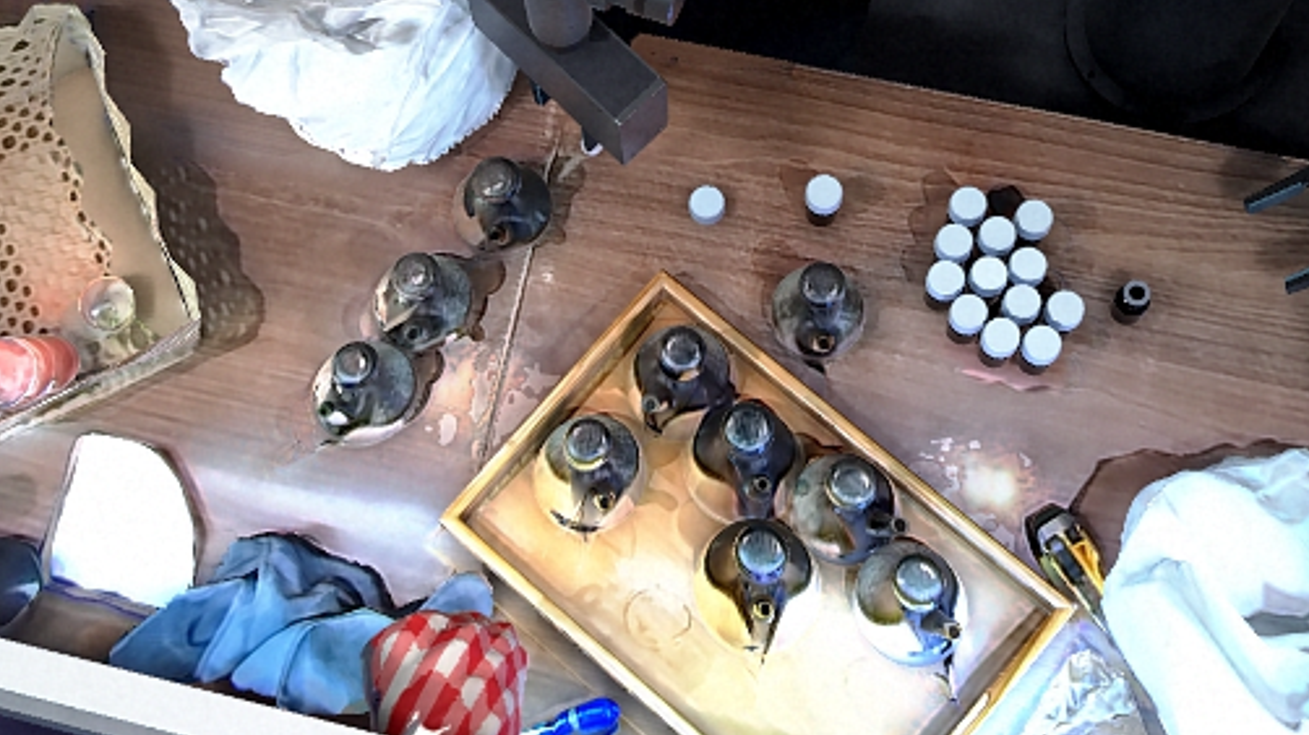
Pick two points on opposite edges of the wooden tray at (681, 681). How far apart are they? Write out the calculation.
True size ≈ 25.1 cm
Endpoints: (642, 703), (865, 432)
Size in pixels = √((865 − 642)² + (703 − 432)²) = 351 px
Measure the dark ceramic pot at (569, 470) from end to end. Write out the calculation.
True size ≈ 8.2 cm
Endpoints: (534, 474), (646, 474)
Size in pixels = 646 − 534 = 112 px
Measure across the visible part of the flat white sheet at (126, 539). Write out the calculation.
True size ≈ 11.7 cm
Endpoints: (113, 599), (147, 445)
Size in pixels = √((147 − 113)² + (599 − 445)²) = 158 px
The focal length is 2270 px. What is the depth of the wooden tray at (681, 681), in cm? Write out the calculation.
Depth = focal length × true size ÷ size in pixels = 2270 × 25.1 ÷ 351 = 162.3 cm
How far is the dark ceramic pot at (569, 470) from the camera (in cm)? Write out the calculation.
Depth = focal length × true size ÷ size in pixels = 2270 × 8.2 ÷ 112 = 166.2 cm
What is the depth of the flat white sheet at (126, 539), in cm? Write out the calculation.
Depth = focal length × true size ÷ size in pixels = 2270 × 11.7 ÷ 158 = 168.1 cm
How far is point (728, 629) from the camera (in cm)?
161.4
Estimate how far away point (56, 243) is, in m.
1.783
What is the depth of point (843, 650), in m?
1.613
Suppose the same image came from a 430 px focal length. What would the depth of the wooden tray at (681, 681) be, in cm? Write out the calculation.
Depth = focal length × true size ÷ size in pixels = 430 × 25.1 ÷ 351 = 30.7 cm
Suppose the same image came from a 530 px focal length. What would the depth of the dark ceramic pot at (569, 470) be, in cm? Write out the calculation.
Depth = focal length × true size ÷ size in pixels = 530 × 8.2 ÷ 112 = 38.8 cm
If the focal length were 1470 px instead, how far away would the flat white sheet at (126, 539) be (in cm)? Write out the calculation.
Depth = focal length × true size ÷ size in pixels = 1470 × 11.7 ÷ 158 = 108.9 cm
